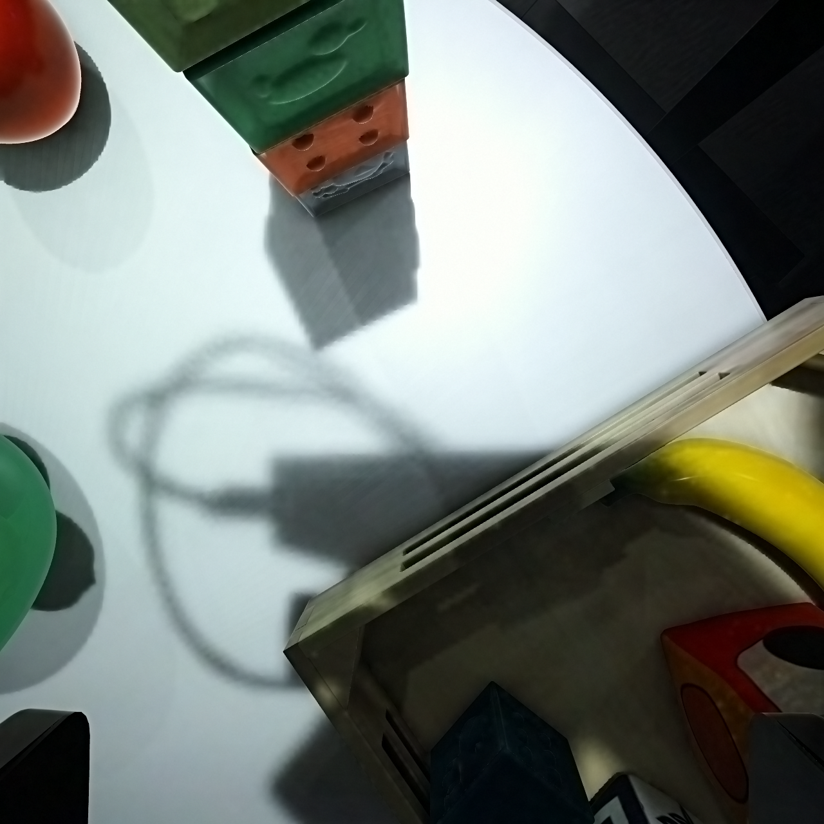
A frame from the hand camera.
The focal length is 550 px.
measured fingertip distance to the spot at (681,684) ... 26.5 centimetres
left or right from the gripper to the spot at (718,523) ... right
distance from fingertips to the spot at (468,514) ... 21.3 centimetres
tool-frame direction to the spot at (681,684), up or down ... down
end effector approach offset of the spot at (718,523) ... 21.6 centimetres
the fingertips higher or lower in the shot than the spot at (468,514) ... lower
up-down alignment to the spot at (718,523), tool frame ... down by 1.5 centimetres
